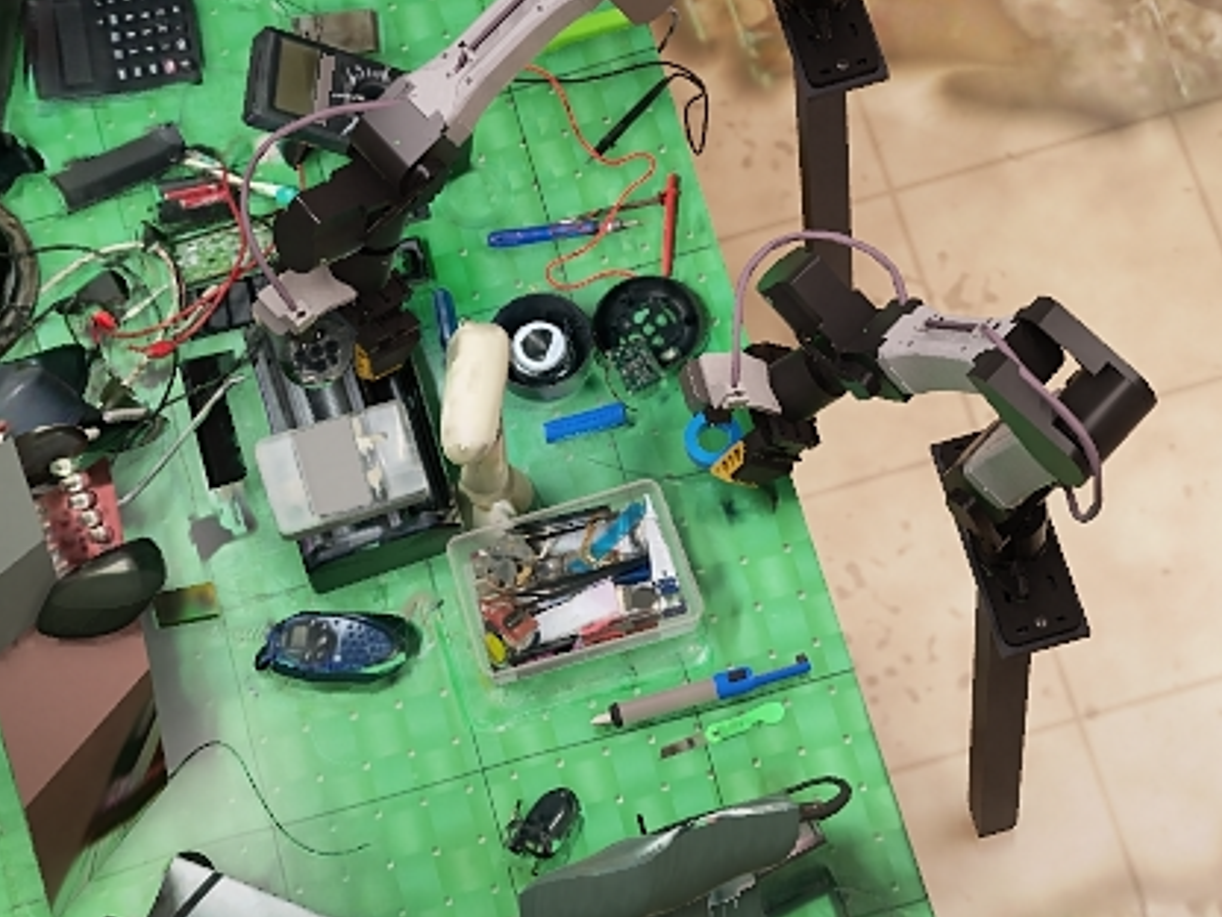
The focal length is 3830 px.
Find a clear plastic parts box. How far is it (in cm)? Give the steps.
Location: (671, 627)
Edge pixels: (464, 616), (684, 550)
Span in the image = √((684 - 464)² + (616 - 550)²) = 230 px
Real span ≈ 20.3 cm
Distance from the camera = focal length × real span / span in the image = 3830 × 20.3 / 230 = 338.0 cm
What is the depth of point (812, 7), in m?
3.576
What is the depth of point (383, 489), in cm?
335.8
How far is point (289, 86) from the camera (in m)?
3.506
